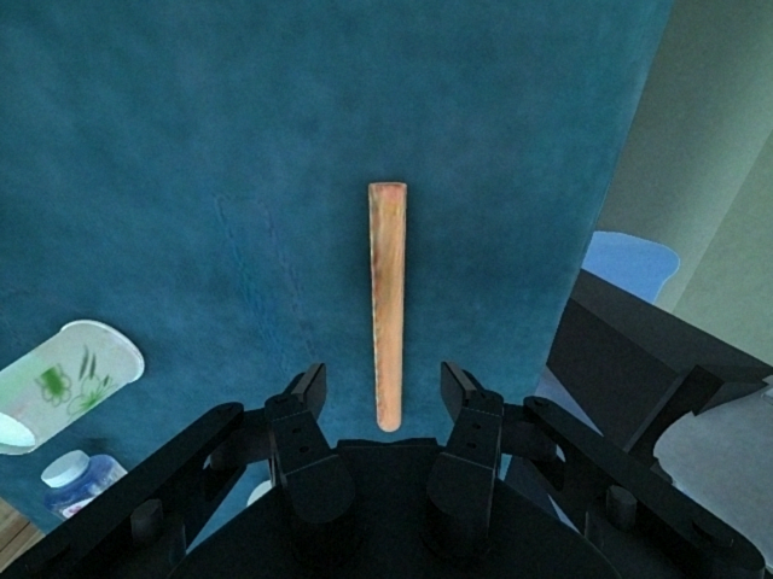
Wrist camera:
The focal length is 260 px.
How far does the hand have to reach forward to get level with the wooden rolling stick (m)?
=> Around 0.056 metres.
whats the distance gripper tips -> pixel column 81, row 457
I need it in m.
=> Around 0.395 metres.
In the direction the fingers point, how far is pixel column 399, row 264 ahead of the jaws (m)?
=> Around 0.051 metres.
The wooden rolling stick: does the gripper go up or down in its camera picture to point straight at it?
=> Up.
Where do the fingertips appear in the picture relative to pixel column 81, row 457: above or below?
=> Above.
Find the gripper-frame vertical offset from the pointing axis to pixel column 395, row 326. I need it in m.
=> 0.014 metres up.
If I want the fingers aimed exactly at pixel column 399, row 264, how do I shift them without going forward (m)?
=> 0.012 metres to the right; 0.065 metres up.
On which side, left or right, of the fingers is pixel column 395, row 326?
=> Right.
